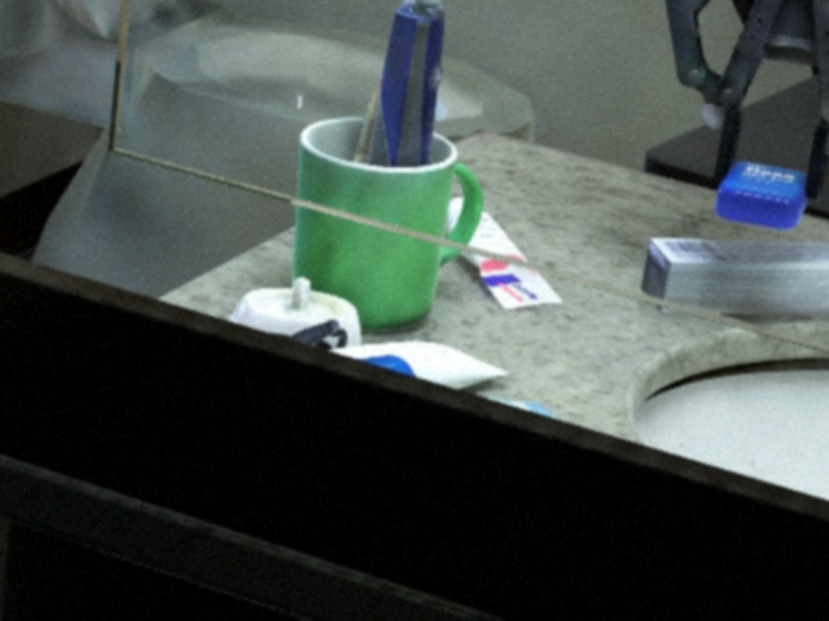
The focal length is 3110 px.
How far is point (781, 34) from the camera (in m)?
1.547
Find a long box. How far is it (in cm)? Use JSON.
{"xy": [748, 274], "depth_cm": 156.8}
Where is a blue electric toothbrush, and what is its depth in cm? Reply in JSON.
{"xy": [409, 34], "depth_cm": 146.0}
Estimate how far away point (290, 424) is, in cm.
124.5
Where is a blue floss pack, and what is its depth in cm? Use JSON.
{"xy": [759, 188], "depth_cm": 153.4}
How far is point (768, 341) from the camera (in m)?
1.565
